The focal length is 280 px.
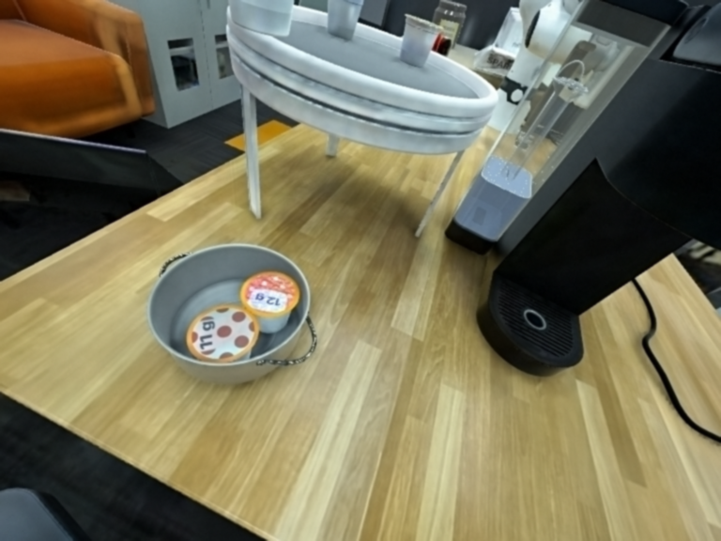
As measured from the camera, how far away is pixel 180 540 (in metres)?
0.66

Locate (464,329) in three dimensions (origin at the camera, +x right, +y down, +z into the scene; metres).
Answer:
(0.127, 0.072, 0.341)

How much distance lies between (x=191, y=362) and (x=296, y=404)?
94 mm

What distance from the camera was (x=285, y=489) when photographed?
0.20m

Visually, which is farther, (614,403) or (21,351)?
(614,403)

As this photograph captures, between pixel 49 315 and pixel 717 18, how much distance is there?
56.1cm

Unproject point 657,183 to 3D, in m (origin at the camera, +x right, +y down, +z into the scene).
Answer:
(0.202, -0.059, 0.189)

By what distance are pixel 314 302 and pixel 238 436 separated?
14.1 cm

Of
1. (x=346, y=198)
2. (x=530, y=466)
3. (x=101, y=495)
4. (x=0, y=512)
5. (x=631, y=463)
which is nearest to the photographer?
(x=0, y=512)

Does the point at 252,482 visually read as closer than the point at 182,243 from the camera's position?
Yes

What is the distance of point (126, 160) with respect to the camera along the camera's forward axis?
38.77 inches

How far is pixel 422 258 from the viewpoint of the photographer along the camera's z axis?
0.41 m

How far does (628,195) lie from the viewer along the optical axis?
0.670 feet

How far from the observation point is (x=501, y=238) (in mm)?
433

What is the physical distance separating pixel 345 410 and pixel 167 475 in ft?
0.43

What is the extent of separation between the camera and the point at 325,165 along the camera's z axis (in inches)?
20.54

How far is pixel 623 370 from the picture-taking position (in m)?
0.36
